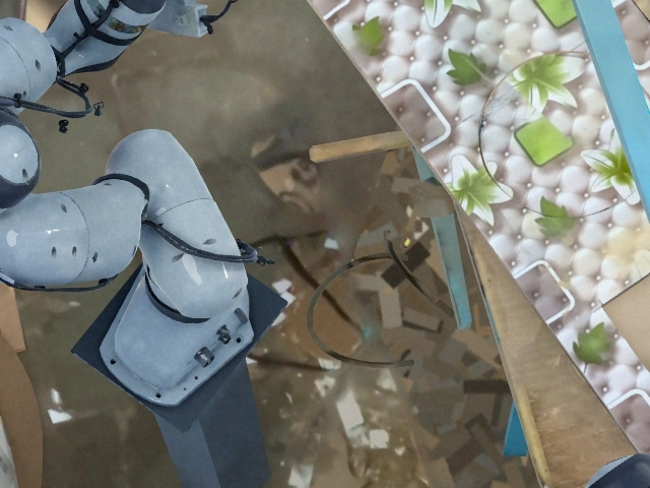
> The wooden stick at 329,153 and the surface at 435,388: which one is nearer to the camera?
the wooden stick at 329,153
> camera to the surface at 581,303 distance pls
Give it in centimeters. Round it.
300 cm
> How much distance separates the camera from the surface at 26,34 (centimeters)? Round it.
254 cm
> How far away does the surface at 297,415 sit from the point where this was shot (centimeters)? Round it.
400 cm
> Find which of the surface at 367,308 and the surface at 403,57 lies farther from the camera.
the surface at 367,308
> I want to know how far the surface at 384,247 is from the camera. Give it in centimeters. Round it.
410 cm
